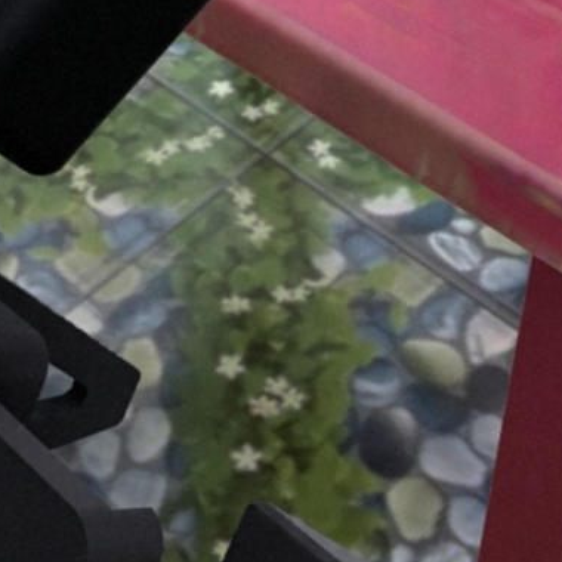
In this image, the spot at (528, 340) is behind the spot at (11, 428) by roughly 315 mm.
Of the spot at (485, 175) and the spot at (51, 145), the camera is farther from the spot at (485, 175).
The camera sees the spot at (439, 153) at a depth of 434 mm.
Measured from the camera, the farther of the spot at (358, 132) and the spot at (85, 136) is the spot at (358, 132).
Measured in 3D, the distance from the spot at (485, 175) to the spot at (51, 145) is 296 mm.
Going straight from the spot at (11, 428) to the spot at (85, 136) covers 40 mm.
